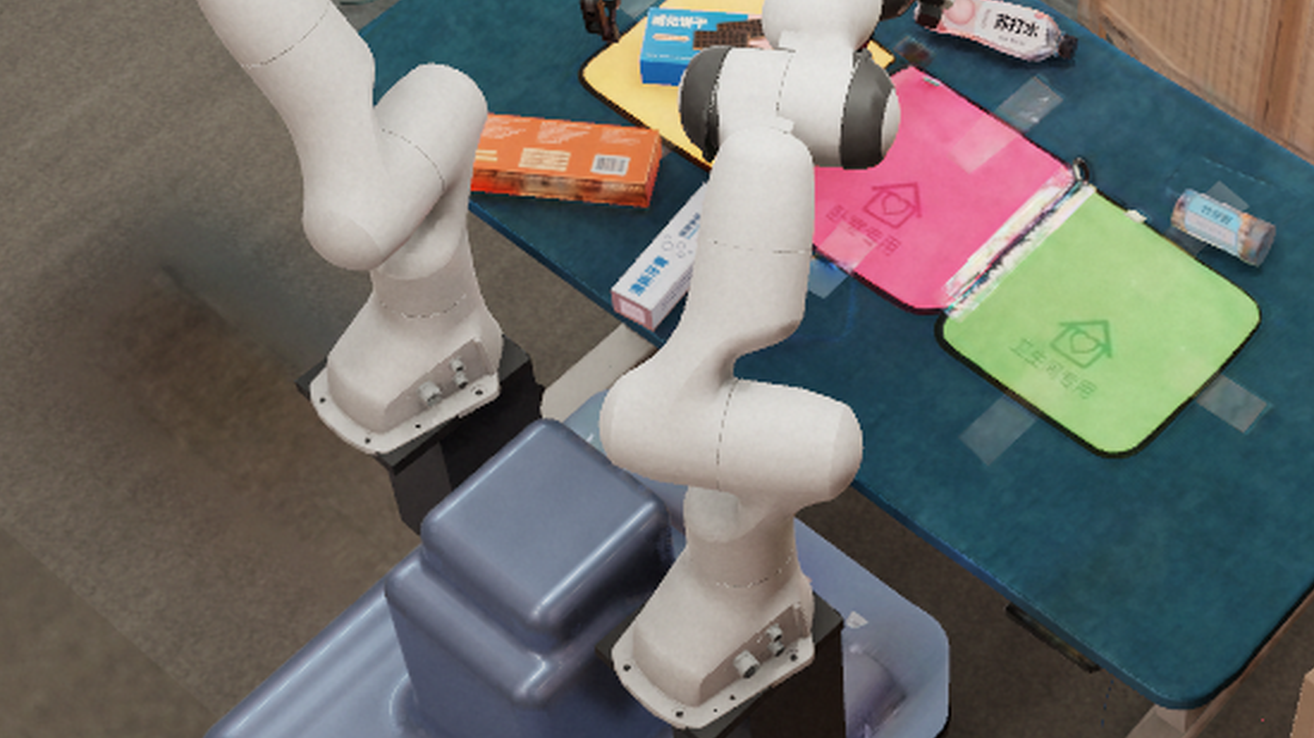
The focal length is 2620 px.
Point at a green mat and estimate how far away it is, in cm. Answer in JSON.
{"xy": [1069, 309], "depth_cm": 308.7}
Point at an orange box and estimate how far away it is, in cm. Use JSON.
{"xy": [502, 151], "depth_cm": 316.2}
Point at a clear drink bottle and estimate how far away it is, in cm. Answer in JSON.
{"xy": [1038, 27], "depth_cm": 329.8}
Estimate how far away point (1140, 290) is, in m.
3.108
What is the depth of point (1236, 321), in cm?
308.3
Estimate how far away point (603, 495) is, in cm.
287.0
